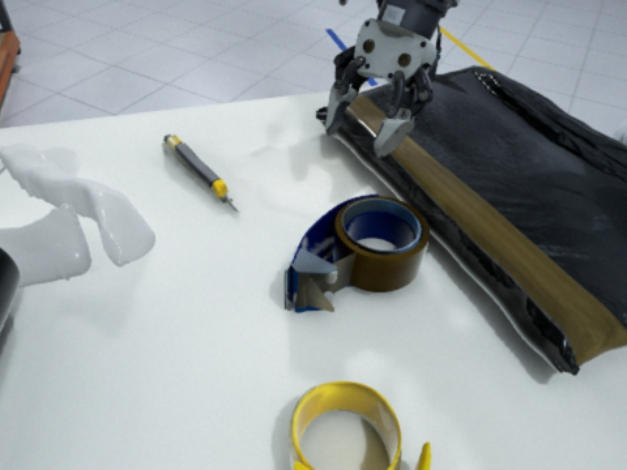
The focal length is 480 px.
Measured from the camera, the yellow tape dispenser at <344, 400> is 0.373 m away.
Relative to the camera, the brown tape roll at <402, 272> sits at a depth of 0.462 m.
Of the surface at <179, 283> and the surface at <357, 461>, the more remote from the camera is the surface at <179, 283>.
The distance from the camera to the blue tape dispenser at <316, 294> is 0.439 m.
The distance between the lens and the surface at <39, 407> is 0.385 m.
